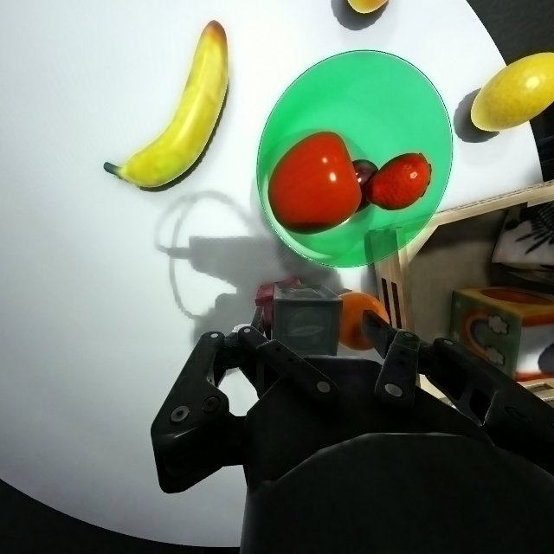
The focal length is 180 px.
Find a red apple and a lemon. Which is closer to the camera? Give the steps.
Red apple: pixel (331, 186), depth: about 12.0 cm
Lemon: pixel (530, 98), depth: about 15.6 cm
Compare the depths: 12.0 < 15.6
Closer: red apple
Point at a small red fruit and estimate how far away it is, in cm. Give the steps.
Pixel: (396, 181)
Edge pixels: (384, 163), (413, 202)
Size in the image = sqrt((413 - 384)^2 + (202 - 163)^2) = 49 px
True size: about 4.1 cm
Distance = focal length * true size / size in the image = 180 * 4.1 / 49 = 15.1 cm
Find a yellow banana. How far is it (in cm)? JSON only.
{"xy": [209, 55], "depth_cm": 16.1}
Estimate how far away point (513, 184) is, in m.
0.216
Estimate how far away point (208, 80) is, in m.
0.166
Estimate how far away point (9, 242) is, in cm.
23.4
